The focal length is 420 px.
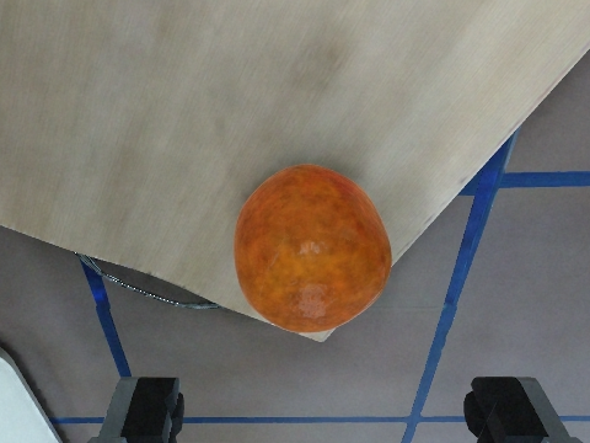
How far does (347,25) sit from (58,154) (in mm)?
150

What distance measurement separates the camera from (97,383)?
337 mm

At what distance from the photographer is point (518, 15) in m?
0.176

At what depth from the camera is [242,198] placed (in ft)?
0.728

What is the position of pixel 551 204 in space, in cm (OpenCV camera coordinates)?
(14.9, -1.0, 25.1)

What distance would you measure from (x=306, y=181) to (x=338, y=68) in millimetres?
53

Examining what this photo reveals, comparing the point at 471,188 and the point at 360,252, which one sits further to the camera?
the point at 471,188

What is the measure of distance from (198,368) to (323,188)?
0.720ft

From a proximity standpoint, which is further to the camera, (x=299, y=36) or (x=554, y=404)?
(x=554, y=404)

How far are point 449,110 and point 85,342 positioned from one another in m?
0.290

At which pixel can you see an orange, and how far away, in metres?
[332,229], 0.163 metres

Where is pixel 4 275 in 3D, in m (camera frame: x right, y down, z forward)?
(-0.190, 0.035, 0.268)

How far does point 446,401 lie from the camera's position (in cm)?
36.3

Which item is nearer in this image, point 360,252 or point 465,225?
point 360,252

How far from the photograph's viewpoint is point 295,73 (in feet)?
0.610

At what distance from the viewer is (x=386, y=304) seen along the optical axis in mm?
294

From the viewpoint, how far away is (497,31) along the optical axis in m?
0.180

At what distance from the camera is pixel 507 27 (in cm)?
17.9
